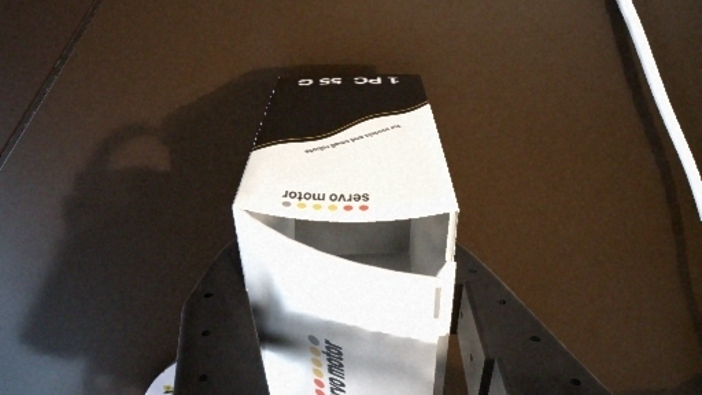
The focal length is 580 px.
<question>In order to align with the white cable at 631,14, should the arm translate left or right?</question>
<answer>Right</answer>
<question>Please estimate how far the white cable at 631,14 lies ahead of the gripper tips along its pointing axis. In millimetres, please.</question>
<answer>About 51 mm</answer>
